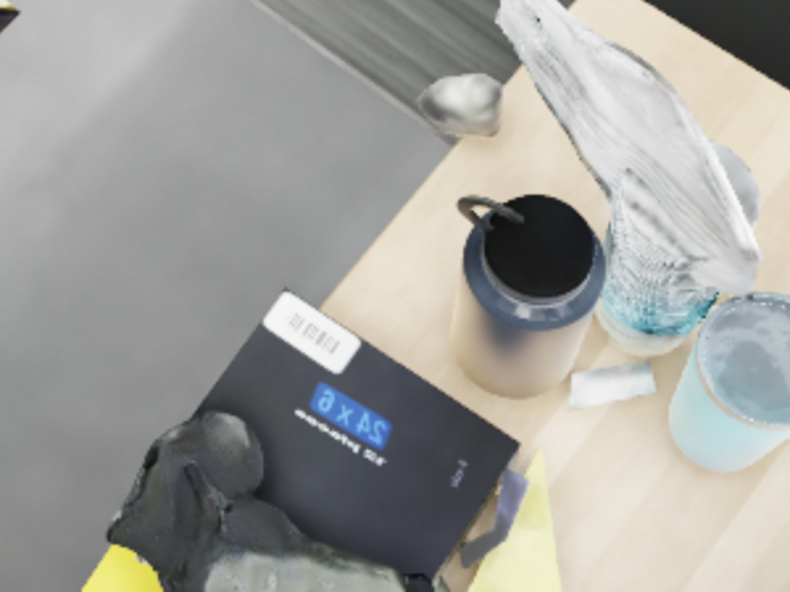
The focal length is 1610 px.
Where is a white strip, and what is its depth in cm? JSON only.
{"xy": [604, 390], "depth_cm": 111.1}
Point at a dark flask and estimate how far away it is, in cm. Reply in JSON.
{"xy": [551, 274], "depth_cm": 95.7}
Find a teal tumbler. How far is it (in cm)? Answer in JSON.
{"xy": [759, 390], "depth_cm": 95.1}
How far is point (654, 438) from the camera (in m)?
1.098
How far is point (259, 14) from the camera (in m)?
2.448
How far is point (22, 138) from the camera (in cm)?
239.9
